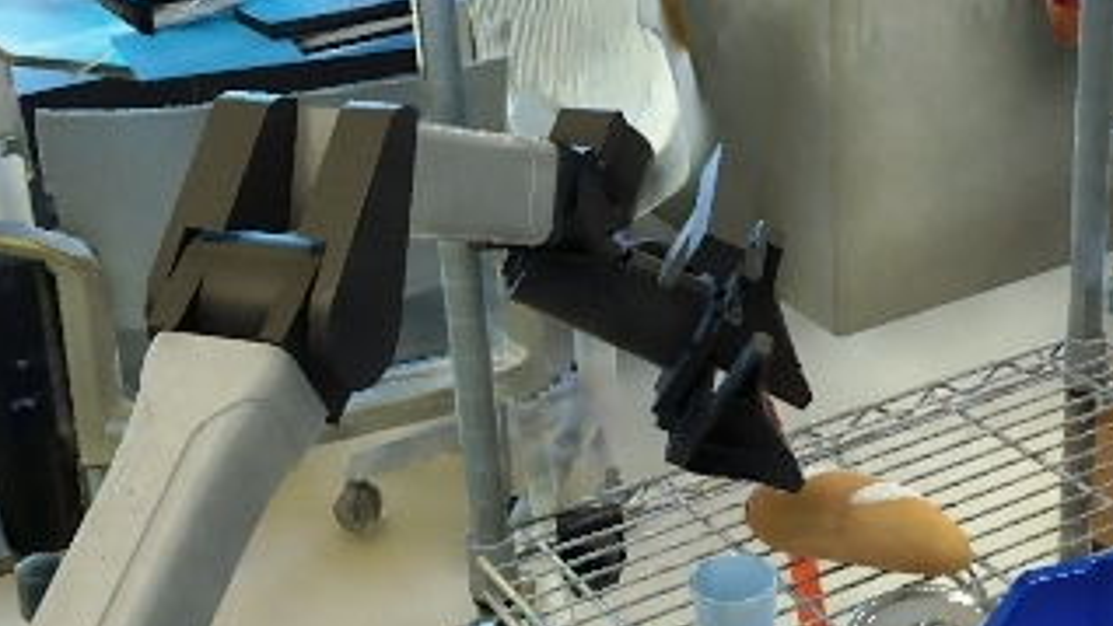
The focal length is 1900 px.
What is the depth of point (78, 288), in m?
1.986
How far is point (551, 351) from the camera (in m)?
3.098
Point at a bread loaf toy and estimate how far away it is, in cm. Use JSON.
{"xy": [908, 543], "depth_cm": 114.1}
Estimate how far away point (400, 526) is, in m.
2.634
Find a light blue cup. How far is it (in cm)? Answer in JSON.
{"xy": [733, 624], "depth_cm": 104.4}
